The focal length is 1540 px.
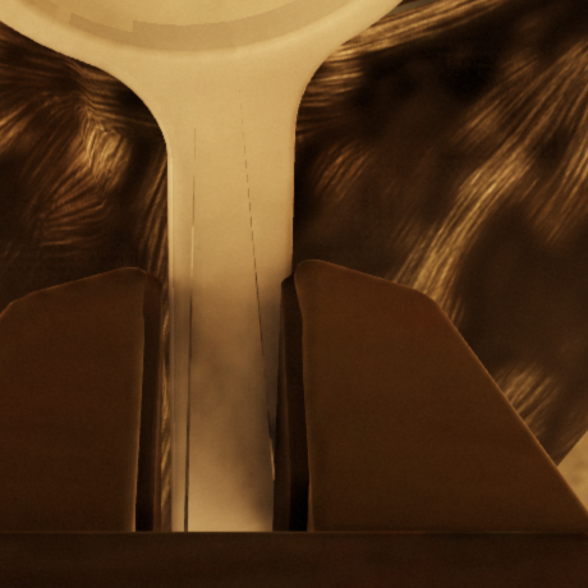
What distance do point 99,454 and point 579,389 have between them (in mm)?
76

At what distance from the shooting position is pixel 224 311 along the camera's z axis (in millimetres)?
109

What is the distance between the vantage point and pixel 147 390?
9.4 cm

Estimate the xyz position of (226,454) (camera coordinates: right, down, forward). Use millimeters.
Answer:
(-5, 12, 114)

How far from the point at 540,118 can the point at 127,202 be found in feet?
0.127

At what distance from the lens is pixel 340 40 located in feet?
0.336

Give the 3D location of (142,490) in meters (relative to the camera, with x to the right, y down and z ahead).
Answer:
(-0.008, 0.011, 0.084)

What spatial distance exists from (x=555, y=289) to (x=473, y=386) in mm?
56

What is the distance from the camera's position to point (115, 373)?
93mm

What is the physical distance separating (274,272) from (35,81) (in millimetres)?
41

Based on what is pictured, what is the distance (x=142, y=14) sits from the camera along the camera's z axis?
0.101m

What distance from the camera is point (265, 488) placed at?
11.6cm

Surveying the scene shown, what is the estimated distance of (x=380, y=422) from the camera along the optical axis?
0.289ft

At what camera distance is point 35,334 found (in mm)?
98

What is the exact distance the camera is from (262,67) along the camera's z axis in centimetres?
10.2

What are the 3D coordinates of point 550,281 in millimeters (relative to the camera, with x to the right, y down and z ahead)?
(24, -1, 147)
